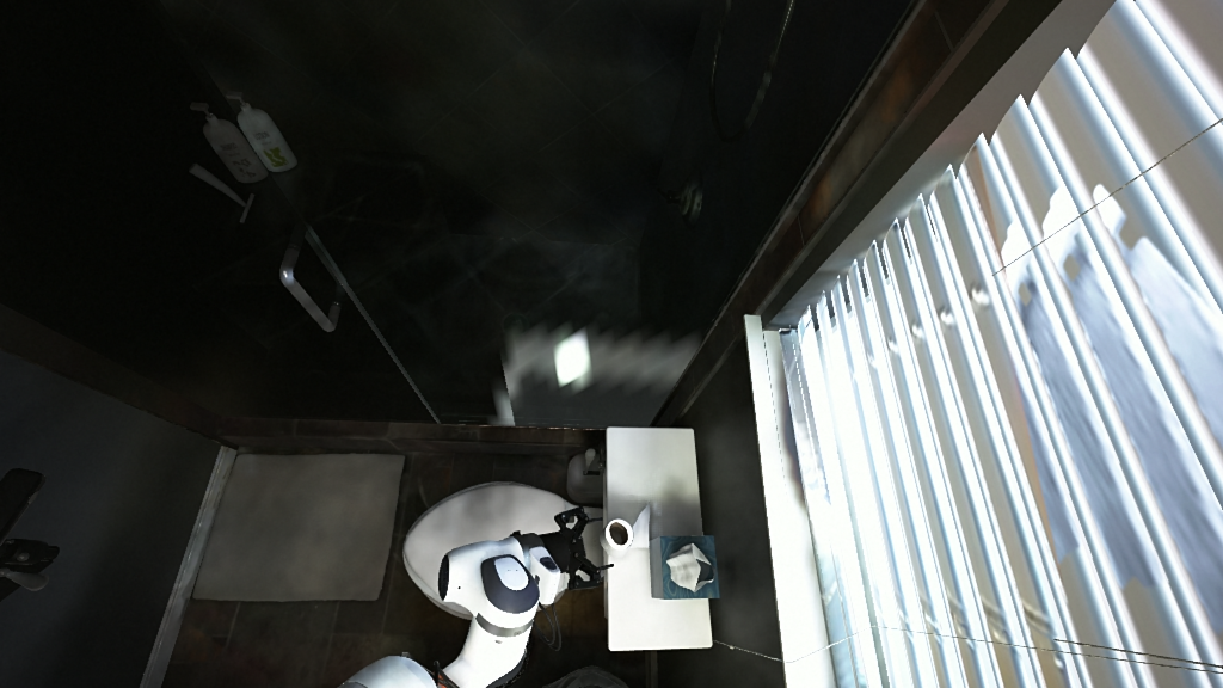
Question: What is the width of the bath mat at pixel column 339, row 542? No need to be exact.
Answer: 59 centimeters

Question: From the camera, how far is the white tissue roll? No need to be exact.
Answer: 103 centimeters

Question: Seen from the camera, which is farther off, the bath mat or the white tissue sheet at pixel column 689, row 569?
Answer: the bath mat

